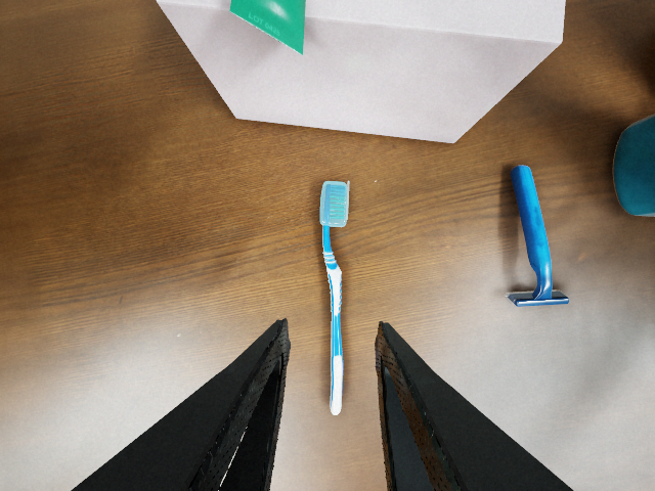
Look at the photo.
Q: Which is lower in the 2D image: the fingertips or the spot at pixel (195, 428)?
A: The spot at pixel (195, 428) is lower in the 2D image.
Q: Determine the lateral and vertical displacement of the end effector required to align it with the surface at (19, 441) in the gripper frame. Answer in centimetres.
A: Aligning the claw with the surface at (19, 441) in the end effector's frame takes 26.1 centimetres left and 15.9 centimetres down.
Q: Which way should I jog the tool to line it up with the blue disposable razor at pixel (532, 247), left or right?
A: Should be right.
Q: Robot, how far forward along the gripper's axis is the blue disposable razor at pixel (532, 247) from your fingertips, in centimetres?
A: About 9.4 centimetres.
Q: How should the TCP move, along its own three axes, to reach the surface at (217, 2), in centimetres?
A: Go 5.6 centimetres left, 12.8 centimetres up and 7.3 centimetres forward.
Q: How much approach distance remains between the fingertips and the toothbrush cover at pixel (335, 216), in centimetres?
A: 10.3 centimetres or so.
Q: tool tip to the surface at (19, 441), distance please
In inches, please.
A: Close to 12.1 inches.
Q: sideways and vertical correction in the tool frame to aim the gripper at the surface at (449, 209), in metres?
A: To center the surface at (449, 209) on the tool axis, the gripper moves 0.097 metres right and 0.016 metres up.
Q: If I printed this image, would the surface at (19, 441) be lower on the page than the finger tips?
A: Yes.
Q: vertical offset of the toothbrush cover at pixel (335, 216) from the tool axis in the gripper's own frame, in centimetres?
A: Move the gripper 1.5 centimetres up.
